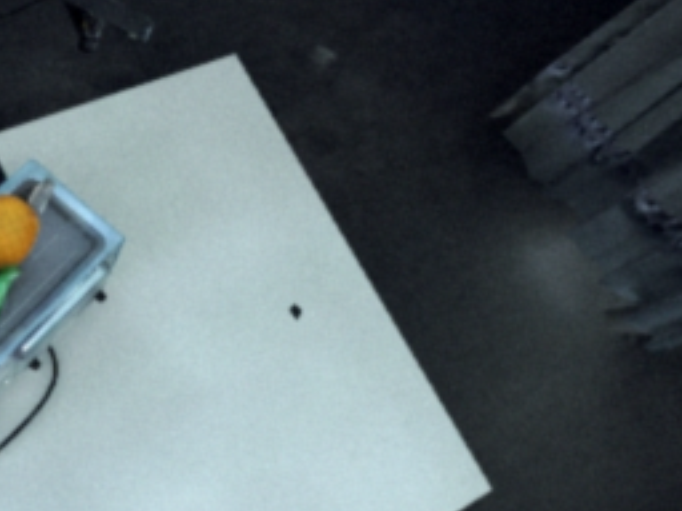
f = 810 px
does the orange pineapple plush at pixel [1, 251] sit closer to the lens than the surface at [478, 288] does
Reply YES or NO.
YES
Is the distance from the camera to the surface at [283, 161] greater than the distance to the surface at [305, 49]? Reply YES or NO.
NO
Measure the straight-line distance from the surface at [283, 161] to the orange pineapple plush at pixel [1, 251]. (Unit: metres)
Roughly 0.65 m
How far from the surface at [273, 328] is the surface at [291, 78], in metres?
Roughly 1.35 m
